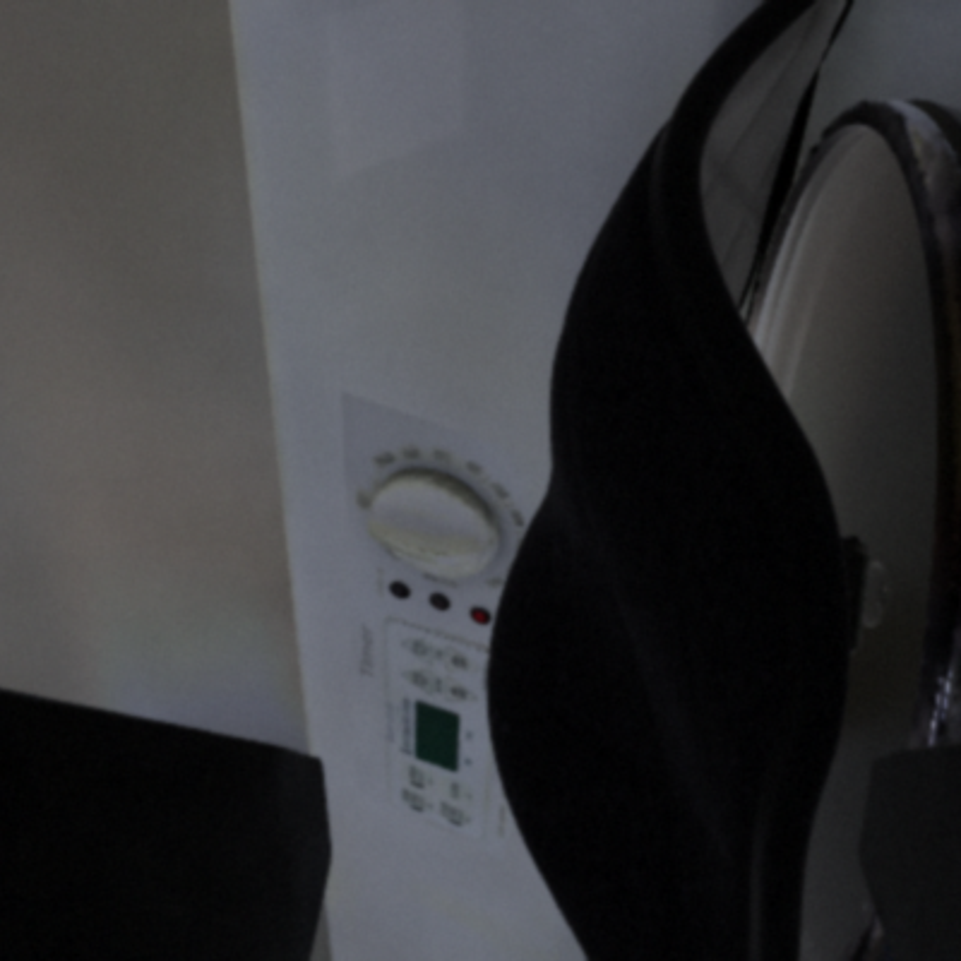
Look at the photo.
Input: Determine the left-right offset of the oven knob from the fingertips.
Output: left 1.6 in
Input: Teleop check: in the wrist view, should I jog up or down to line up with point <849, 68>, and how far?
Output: up 1.3 in
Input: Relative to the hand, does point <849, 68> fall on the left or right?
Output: right
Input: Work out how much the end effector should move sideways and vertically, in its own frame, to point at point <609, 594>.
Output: right 0.3 in / down 1.0 in
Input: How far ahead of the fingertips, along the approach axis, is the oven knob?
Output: 11.4 in
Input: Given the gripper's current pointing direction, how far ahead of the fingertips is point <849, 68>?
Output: 10.7 in
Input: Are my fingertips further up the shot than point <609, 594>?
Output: no
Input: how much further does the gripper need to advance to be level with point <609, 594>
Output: 3.1 in
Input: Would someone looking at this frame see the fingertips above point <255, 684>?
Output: no
